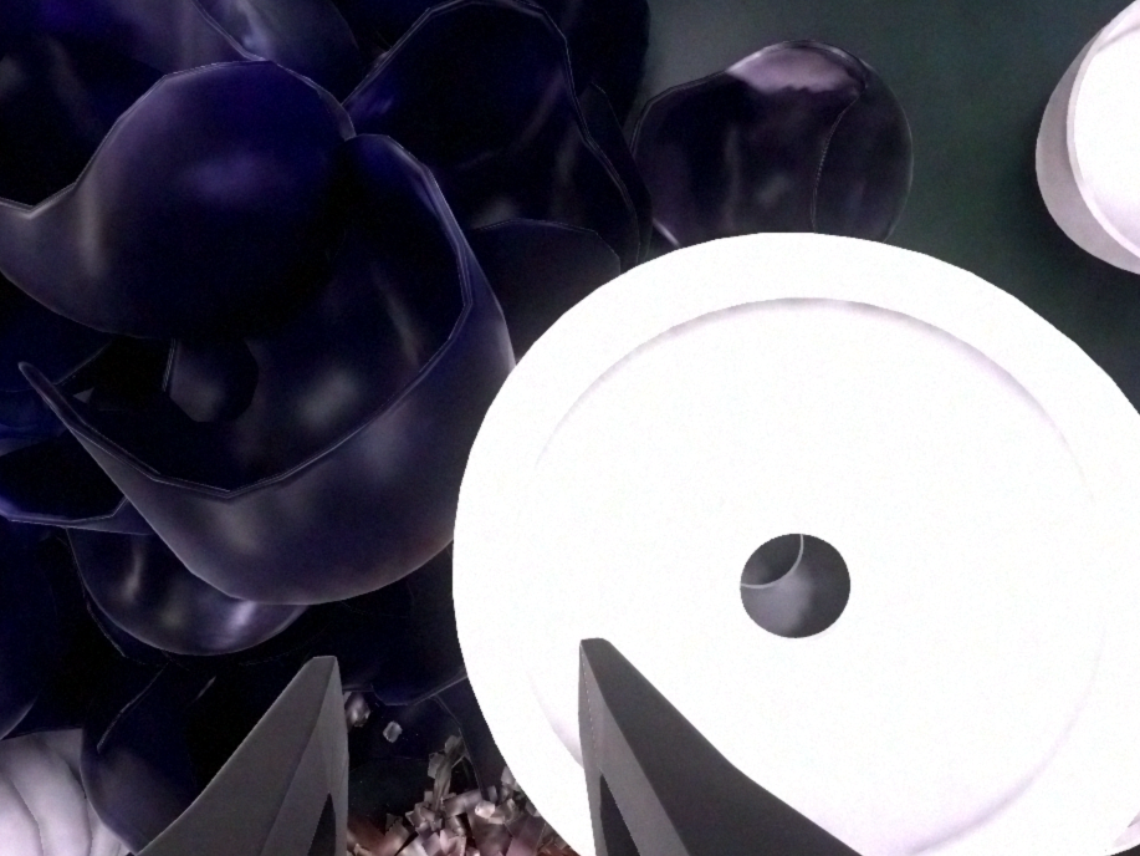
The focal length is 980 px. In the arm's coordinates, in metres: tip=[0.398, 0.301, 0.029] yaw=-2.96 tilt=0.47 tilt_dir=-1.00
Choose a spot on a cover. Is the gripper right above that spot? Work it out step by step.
Cover: pixel (328, 483)
Where the gripper would land: (488, 636)
Offset right in the picture: about -0.037 m
Offset up in the picture: about 0.017 m
Picture right, in the arm's axes = (cos(yaw), sin(yaw)) = (cos(-2.96), sin(-2.96)) = (-0.984, -0.181)
Picture up, in the arm's axes = (-sin(yaw), cos(yaw)) = (0.181, -0.984)
Move = offset right * picture right + offset up * picture up = -0.037 * (-0.984, -0.181) + 0.017 * (0.181, -0.984) = (0.039, -0.010) m
New position = tip + move = (0.398, 0.301) + (0.039, -0.010) = (0.437, 0.291) m
Distance to move = sqrt(0.039^2 + (-0.010)^2) = 0.040 m
Lined up (within 0.02 m)? 0.040 >= 0.02, so no
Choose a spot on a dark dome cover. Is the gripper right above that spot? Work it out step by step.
Dark dome cover: pixel (226, 169)
Where the gripper would land: (488, 636)
Offset right in the picture: about -0.065 m
Offset up in the picture: about 0.083 m
Picture right, in the arm's axes = (cos(yaw), sin(yaw)) = (cos(-2.96), sin(-2.96)) = (-0.984, -0.181)
Picture up, in the arm's axes = (-sin(yaw), cos(yaw)) = (0.181, -0.984)
Move = offset right * picture right + offset up * picture up = -0.065 * (-0.984, -0.181) + 0.083 * (0.181, -0.984) = (0.079, -0.070) m
New position = tip + move = (0.398, 0.301) + (0.079, -0.070) = (0.477, 0.231) m
Distance to move = sqrt(0.079^2 + (-0.070)^2) = 0.106 m
Lined up (within 0.02 m)? 0.106 >= 0.02, so no
